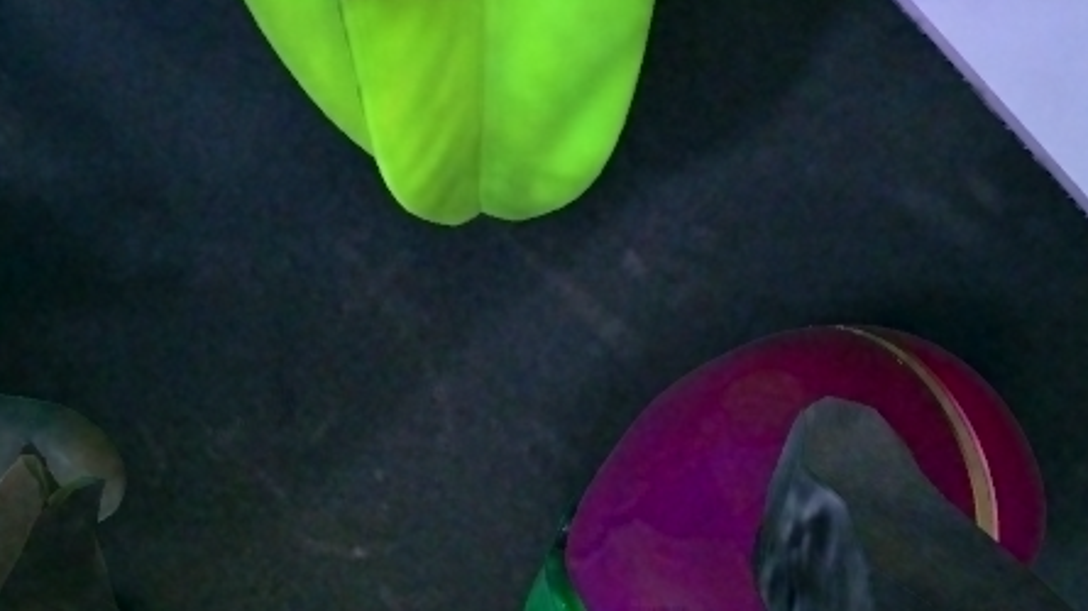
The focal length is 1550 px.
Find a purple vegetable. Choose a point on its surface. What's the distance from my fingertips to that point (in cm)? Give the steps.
Where the fingertips would meet: pixel (444, 477), depth ≈ 11.0 cm
Purple vegetable: pixel (986, 448), depth ≈ 15.5 cm
Forward = object depth − fingertip depth = 15.5 − 11.0 = 4.5 cm
Right of the fingertips ≈ 5.5 cm
Down from the fingertips ≈ 0.6 cm
Total distance = √(forward² + right² + down²) = √(4.5² + 5.5² + 0.6²) = 7.1 cm
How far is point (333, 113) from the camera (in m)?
0.18
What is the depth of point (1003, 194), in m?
0.17
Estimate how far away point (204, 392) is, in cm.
25.2
